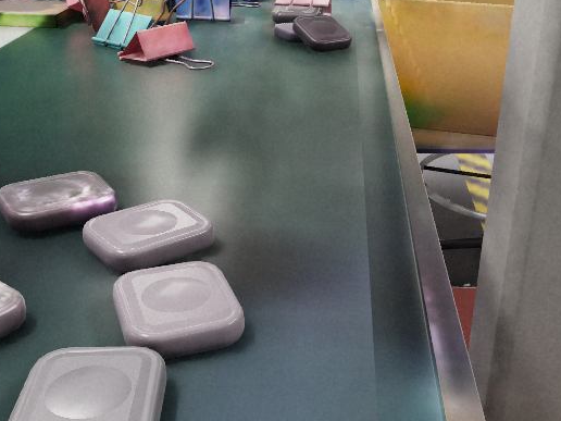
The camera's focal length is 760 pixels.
From the look of it, the spot at (159, 283) is 27.4cm from the camera.
The segment joining the spot at (285, 248) and the spot at (304, 280) has a length of 2.8cm.
Comparing how far the spot at (77, 104) and the spot at (285, 248) are from the camera, the farther is the spot at (77, 104).
Between the spot at (304, 280) and the spot at (548, 34), the lens is nearest to the spot at (304, 280).
The photo places the spot at (166, 277) at a depth of 27.8cm.
From the lens, the spot at (2, 125) is about 46.6cm away.
The vector from the spot at (159, 283) to the spot at (2, 125) has a length of 24.0cm.
The Euclidean distance from the spot at (77, 104) to the spot at (166, 277) measures 26.0cm.
